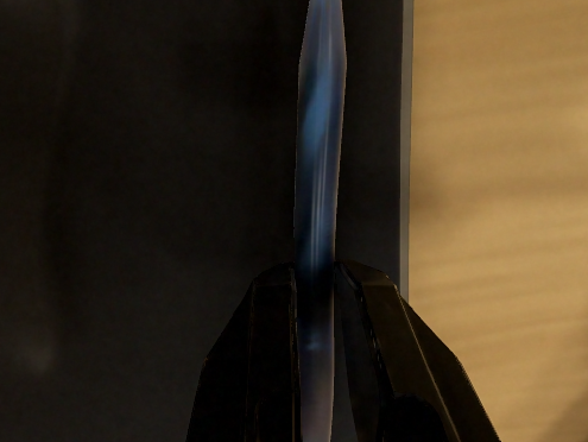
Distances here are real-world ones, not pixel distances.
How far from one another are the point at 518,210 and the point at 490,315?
0.036 m

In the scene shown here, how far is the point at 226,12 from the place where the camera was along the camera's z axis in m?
0.104

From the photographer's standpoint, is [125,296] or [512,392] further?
[512,392]

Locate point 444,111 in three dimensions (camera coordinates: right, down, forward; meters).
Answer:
(0.041, -0.030, 0.118)

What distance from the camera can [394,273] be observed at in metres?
0.130

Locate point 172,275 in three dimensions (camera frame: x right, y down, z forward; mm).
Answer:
(-36, 16, 127)

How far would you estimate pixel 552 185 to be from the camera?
0.126 m

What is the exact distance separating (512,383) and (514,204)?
6.5 centimetres

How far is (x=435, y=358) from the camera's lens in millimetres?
70

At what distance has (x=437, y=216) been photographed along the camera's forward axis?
0.128 metres

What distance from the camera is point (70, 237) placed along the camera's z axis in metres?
0.122

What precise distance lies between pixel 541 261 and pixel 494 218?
22 mm

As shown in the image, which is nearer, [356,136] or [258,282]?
[258,282]

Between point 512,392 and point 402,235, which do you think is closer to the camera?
point 402,235

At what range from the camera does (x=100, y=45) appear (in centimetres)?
10.5

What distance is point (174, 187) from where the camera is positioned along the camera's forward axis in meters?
0.118

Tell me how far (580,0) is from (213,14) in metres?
0.092

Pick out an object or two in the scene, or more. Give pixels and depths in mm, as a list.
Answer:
- blue pen (315, 98): 86 mm
